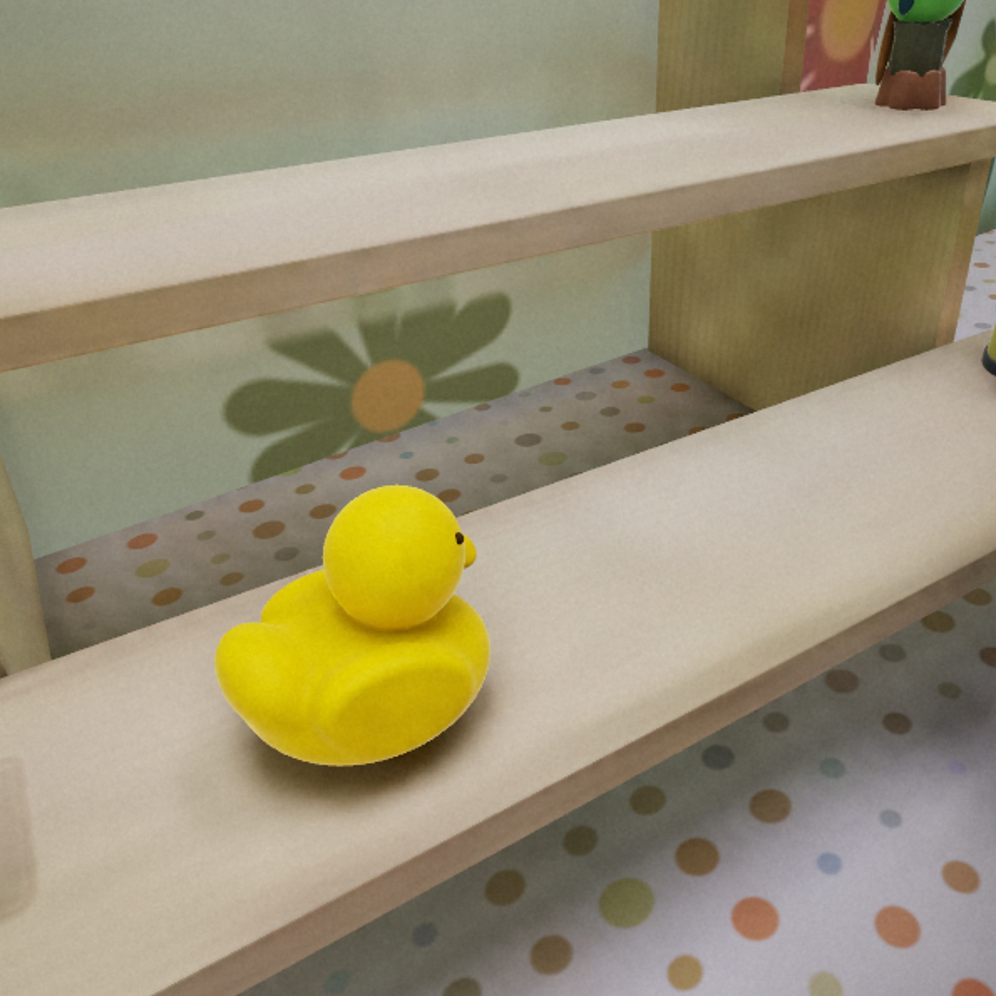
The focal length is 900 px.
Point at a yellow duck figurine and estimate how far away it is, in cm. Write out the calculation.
Position in the image: (352, 673)
Opposite edges: (274, 748), (470, 539)
Apparent size = √((470 − 274)² + (748 − 539)²) = 287 px
Physical size ≈ 3.8 cm
Distance = focal length × physical size ÷ apparent size = 900 × 3.8 ÷ 287 = 11.9 cm
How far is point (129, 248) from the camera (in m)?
0.154
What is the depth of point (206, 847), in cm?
11.9
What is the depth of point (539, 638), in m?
0.152
